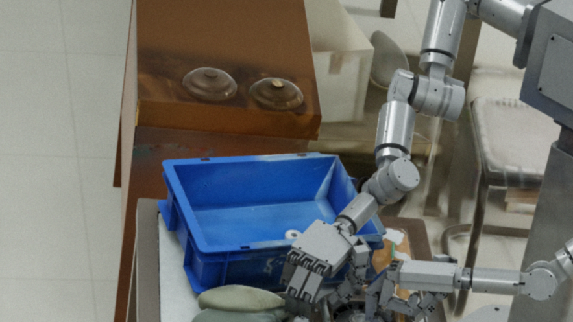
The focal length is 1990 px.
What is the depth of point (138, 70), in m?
4.793
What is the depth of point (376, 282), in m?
3.803
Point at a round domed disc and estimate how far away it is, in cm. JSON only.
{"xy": [277, 90], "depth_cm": 475.8}
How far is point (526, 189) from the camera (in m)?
5.198
